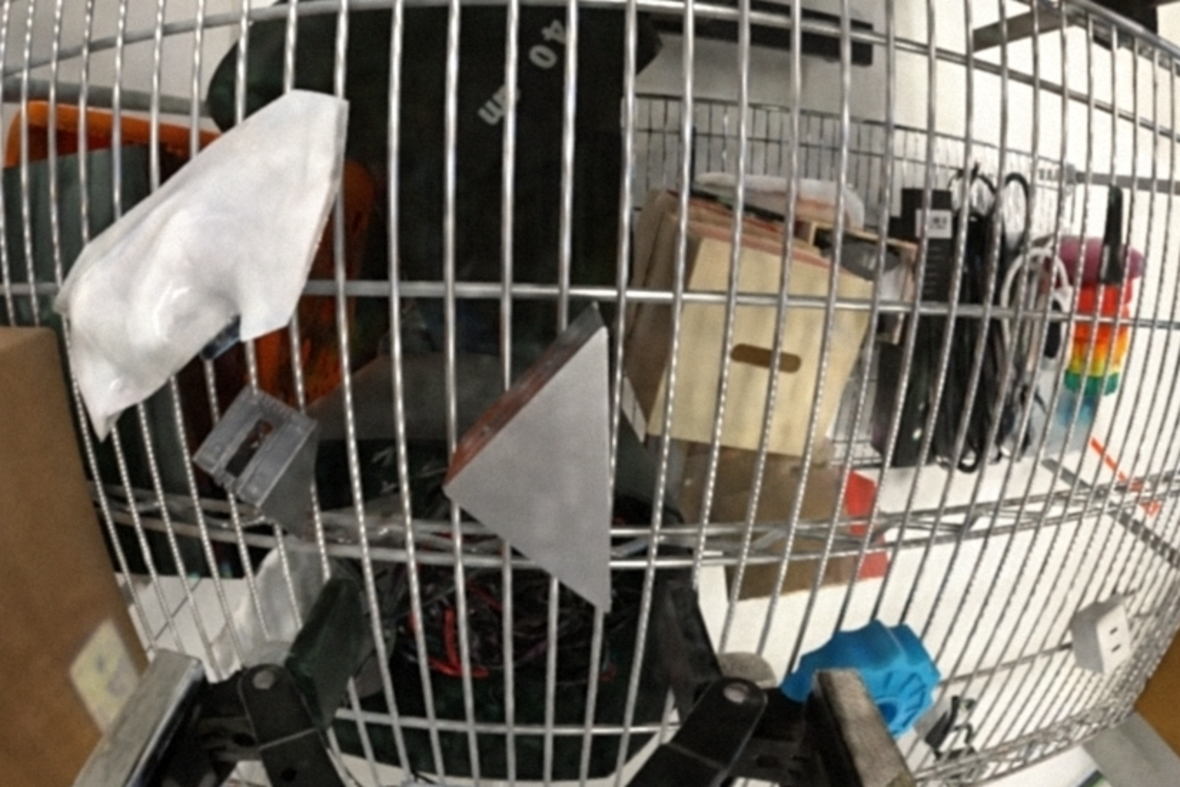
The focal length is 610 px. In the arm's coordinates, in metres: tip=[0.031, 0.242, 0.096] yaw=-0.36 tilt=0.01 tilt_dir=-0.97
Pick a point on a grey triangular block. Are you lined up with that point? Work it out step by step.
Grey triangular block: at (541, 492)
Spot straight below the gripper: (518, 516)
Gap right in the picture ≈ 0.007 m
Gap up in the picture ≈ 0.009 m
Picture right, in the arm's axes = (cos(yaw), sin(yaw)) = (cos(-0.36), sin(-0.36)) = (0.936, -0.352)
Picture up, in the arm's axes = (-sin(yaw), cos(yaw)) = (0.352, 0.936)
Move = gap right × picture right + gap up × picture up = 0.007 × (0.936, -0.352) + 0.009 × (0.352, 0.936) = (0.010, 0.006) m
New position = tip + move = (0.031, 0.242) + (0.010, 0.006) = (0.041, 0.248) m
Length of the move = √(0.010² + 0.006²) = 0.012 m
Lined up (within 0.02 m)? 0.012 < 0.02, so yes
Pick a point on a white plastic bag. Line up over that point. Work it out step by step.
White plastic bag: at (140, 285)
Spot straight below the gripper: (518, 516)
Gap right in the picture ≈ -0.111 m
Gap up in the picture ≈ 0.080 m
Picture right, in the arm's axes = (cos(yaw), sin(yaw)) = (cos(-0.36), sin(-0.36)) = (0.936, -0.352)
Picture up, in the arm's axes = (-sin(yaw), cos(yaw)) = (0.352, 0.936)
Move = gap right × picture right + gap up × picture up = -0.111 × (0.936, -0.352) + 0.080 × (0.352, 0.936) = (-0.076, 0.114) m
New position = tip + move = (0.031, 0.242) + (-0.076, 0.114) = (-0.045, 0.356) m
Length of the move = √((-0.076)² + 0.114²) = 0.137 m
Lined up before moving (within 0.02 m)? 0.137 ≥ 0.02, so no
